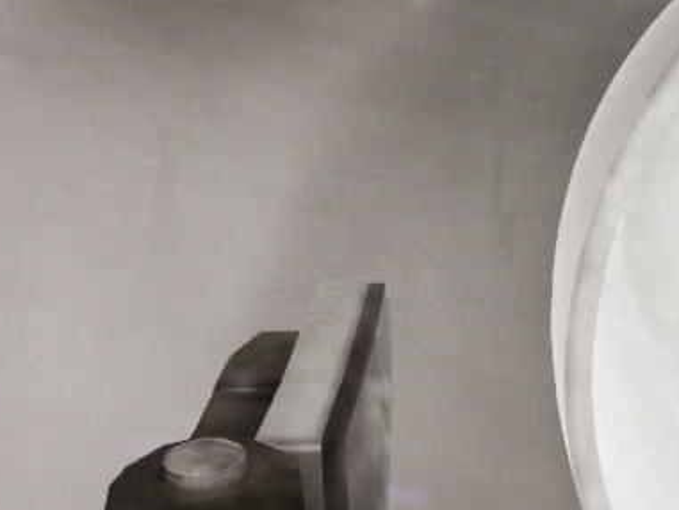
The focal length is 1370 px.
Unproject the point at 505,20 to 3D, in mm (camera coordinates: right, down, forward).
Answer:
(28, -40, 229)

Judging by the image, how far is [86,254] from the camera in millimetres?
235

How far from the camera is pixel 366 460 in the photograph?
109mm

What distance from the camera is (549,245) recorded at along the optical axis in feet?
0.792

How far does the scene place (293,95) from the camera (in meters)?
0.230

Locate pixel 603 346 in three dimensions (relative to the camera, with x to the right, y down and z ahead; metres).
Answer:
(0.041, 0.014, 0.210)

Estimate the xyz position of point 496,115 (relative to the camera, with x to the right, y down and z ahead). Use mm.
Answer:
(27, -24, 233)

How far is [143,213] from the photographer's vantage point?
23.4 centimetres

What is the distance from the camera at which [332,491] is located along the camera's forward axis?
10.1 cm

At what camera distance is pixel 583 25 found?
23.0 centimetres

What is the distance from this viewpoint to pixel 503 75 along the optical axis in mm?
231

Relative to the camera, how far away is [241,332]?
0.241m
